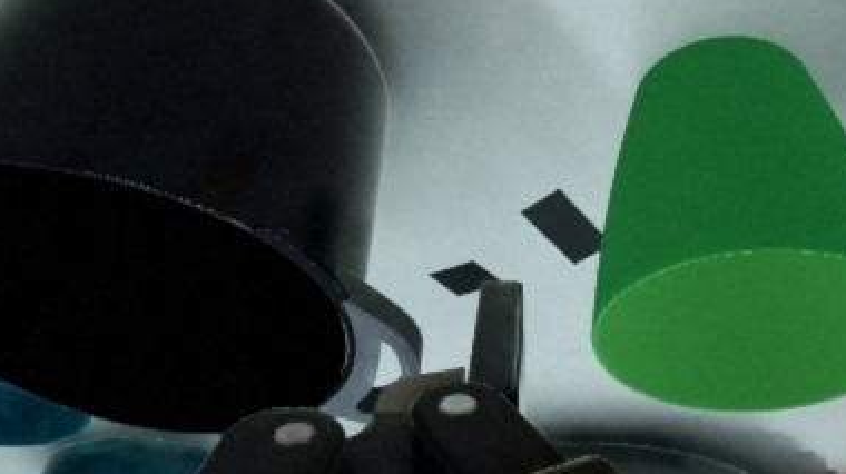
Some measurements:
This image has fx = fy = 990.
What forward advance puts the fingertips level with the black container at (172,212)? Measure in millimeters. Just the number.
133
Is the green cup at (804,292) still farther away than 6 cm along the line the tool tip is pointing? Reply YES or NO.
YES
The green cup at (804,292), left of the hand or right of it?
right
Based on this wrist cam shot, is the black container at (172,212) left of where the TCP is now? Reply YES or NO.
YES
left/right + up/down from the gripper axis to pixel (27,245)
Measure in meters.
0.171 to the left, 0.025 down
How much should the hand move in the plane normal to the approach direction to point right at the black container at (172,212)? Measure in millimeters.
143 to the left, 28 down
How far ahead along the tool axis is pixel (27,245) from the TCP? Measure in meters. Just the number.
0.098
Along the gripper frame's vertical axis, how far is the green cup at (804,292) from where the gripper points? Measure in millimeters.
38 down
